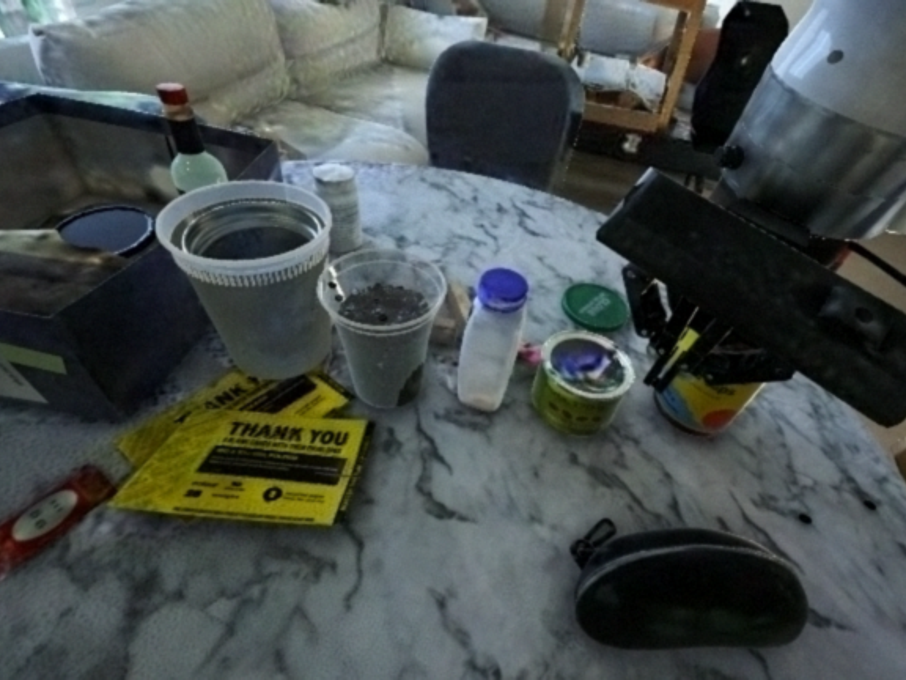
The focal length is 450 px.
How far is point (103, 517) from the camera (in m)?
0.316
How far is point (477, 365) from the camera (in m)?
0.378
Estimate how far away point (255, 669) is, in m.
0.271
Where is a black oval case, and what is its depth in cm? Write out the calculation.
Position in the image: (680, 573)
Opposite edges: (577, 580), (808, 603)
Size in the image = sqrt((808 - 577)**2 + (603 - 580)**2) = 232 px
True size ~ 14.9 cm
Depth = focal length * true size / size in the image = 450 * 14.9 / 232 = 28.9 cm
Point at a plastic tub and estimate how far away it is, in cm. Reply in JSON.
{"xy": [277, 288], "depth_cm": 32.8}
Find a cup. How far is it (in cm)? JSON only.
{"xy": [408, 314], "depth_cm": 33.3}
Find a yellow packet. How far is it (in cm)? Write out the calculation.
Position in the image: (191, 461)
Opposite edges: (149, 458), (360, 474)
Size in the image = sqrt((360 - 149)**2 + (474 - 458)**2) = 212 px
True size ~ 15.3 cm
Depth = focal length * true size / size in the image = 450 * 15.3 / 212 = 32.5 cm
